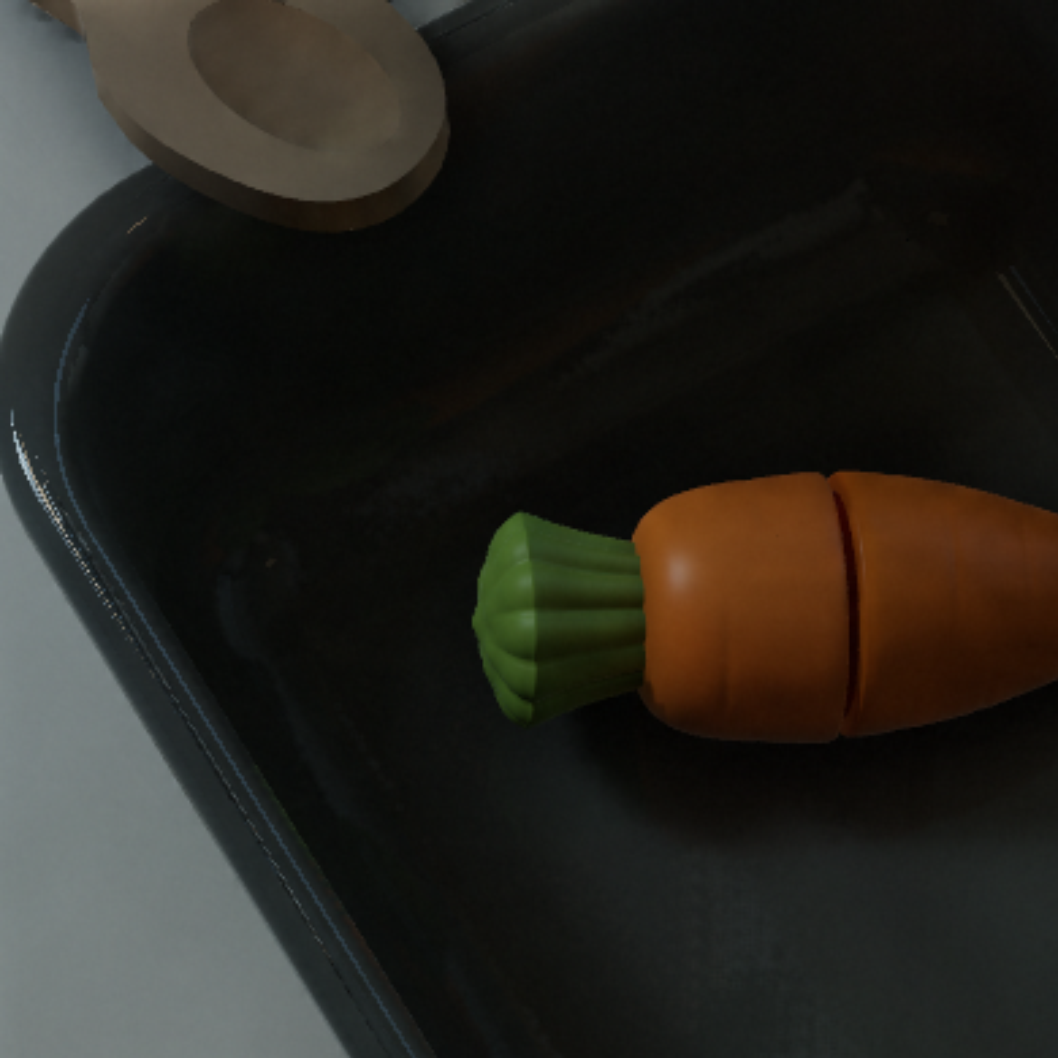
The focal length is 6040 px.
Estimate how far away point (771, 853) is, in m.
0.834
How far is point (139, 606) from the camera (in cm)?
78.0
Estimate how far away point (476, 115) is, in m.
0.826
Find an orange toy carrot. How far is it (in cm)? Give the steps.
Location: (1015, 581)
Endpoints: (985, 491), (994, 704)
Size in the image = √((994 - 985)² + (704 - 491)²) = 213 px
Real size ≈ 2.9 cm
Depth = focal length · real size / size in the image = 6040 · 2.9 / 213 = 82.2 cm
